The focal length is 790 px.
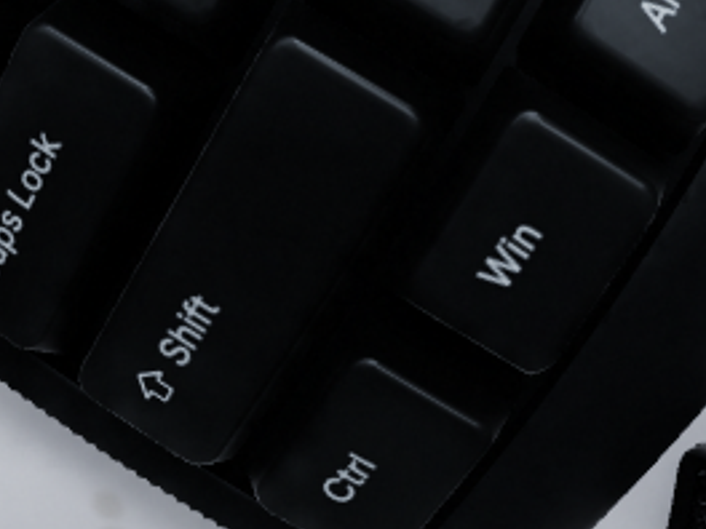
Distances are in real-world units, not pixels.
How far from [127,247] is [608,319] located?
44 millimetres

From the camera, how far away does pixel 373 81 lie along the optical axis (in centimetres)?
5.9

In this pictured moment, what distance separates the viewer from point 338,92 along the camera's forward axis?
0.195 feet

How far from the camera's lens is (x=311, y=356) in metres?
0.07

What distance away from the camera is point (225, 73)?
0.07 m

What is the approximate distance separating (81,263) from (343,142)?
25 mm

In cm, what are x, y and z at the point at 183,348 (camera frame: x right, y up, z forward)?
(-1.4, -0.7, 6.6)

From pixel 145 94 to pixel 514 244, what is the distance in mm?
32

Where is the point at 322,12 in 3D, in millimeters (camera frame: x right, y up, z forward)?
(-2, 22, 67)

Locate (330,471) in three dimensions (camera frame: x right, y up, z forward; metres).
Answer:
(-0.002, -0.018, 0.068)

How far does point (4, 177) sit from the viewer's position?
2.52 inches

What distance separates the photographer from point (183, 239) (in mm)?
64

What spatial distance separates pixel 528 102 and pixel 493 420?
2.7cm

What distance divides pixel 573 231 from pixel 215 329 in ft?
0.10

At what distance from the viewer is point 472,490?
0.07 meters

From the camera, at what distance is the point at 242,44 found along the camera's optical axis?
0.216 feet

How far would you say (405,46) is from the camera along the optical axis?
66mm
